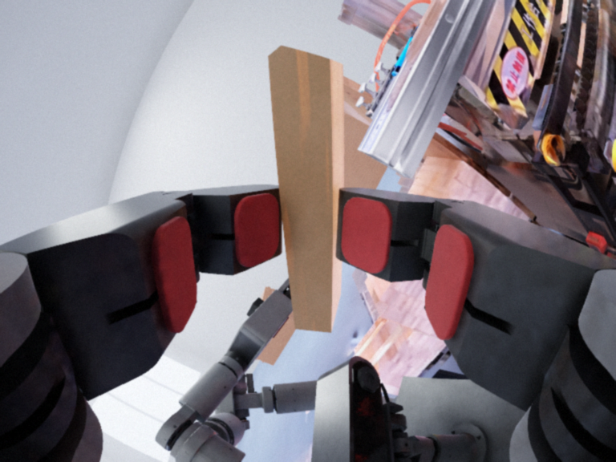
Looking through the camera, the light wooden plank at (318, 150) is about 0.12 m away.
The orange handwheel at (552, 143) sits 0.28 m from the camera.
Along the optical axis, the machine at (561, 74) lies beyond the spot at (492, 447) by 0.09 m.
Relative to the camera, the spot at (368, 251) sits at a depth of 0.13 m.
